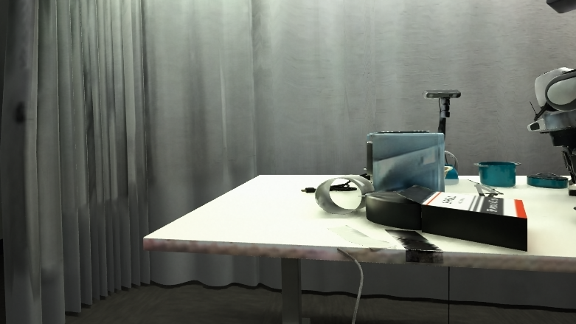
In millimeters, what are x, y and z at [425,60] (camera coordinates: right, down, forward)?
(780, -584, 1498)

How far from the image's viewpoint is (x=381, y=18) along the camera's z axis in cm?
151.4

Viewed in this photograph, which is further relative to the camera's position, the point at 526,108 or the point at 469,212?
the point at 526,108

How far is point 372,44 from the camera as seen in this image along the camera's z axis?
5.035ft

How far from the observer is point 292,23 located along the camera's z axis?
5.206ft

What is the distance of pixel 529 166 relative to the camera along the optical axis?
57.95 inches

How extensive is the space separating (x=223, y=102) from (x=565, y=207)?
5.243 feet

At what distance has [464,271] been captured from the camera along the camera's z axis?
1.580 meters

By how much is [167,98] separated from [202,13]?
0.582 metres

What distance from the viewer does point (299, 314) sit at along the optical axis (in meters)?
0.998

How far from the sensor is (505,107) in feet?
4.766

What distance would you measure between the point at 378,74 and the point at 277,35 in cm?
65.2

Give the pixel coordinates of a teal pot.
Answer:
[492,178]

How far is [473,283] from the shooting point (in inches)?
62.30

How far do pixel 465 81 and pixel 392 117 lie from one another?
0.435m

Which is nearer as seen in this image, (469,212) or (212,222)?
(469,212)

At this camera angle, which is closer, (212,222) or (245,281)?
(212,222)

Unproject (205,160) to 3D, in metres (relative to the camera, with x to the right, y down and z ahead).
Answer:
(-0.530, -0.021, 1.738)
